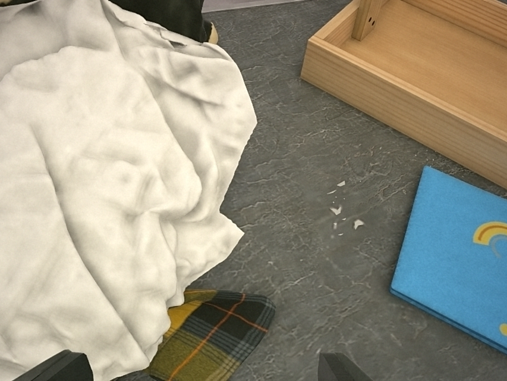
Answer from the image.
Operator: tool tip to the blue folded cloth seen at (444, 264), distance please
[meters] Number only.
Robot: 0.424
Operator: Relative to the TCP, is pixel (357, 362) off to the right? Write 1 for yes and 0 for no.
Robot: 1
Operator: How far ahead of the fingertips, along the gripper's axis, is pixel (357, 362)? [meters] Number only.
Robot: 0.187
Operator: How far must I push the gripper forward so the fingertips line up with pixel (208, 67)? [meters] Number only.
Robot: 0.321
